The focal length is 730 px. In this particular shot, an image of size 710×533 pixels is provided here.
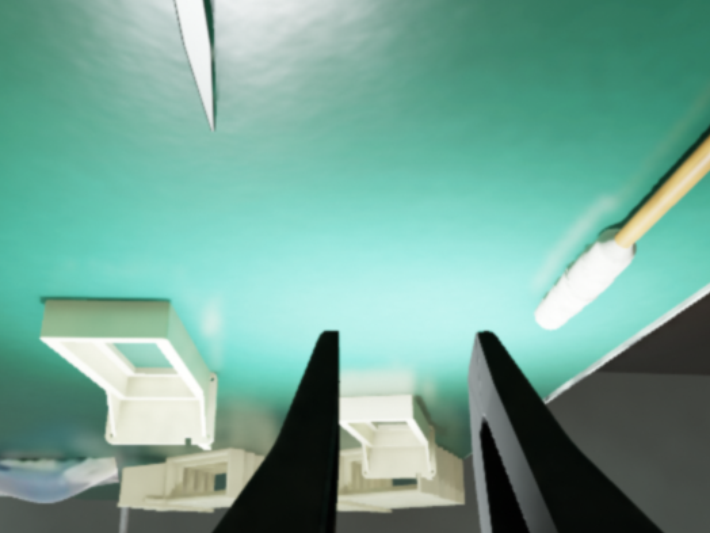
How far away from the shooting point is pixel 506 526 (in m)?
0.121

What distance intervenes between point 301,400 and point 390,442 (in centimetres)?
49.8

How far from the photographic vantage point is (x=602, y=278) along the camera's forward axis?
246mm

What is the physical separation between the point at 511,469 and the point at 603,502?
0.018 meters

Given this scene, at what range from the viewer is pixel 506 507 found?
0.402ft

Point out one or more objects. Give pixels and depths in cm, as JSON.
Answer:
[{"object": "white-tipped wooden stick", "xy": [613, 247], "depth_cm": 23.2}]

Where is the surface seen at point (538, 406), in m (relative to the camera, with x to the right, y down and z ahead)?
(0.028, 0.021, 0.110)

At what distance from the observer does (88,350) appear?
0.341 m

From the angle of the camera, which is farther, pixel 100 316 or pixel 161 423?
pixel 161 423

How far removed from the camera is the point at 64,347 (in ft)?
1.013

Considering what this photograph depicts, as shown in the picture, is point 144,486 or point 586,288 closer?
point 586,288

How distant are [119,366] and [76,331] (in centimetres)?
10.1

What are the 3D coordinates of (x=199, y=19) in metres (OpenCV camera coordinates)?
(-0.029, -0.045, 0.134)

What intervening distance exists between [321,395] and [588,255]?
0.158 metres

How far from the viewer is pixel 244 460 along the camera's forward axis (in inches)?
29.37

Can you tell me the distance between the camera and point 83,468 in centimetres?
79.8

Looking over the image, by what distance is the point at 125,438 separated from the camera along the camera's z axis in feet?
1.326

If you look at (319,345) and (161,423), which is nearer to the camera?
(319,345)
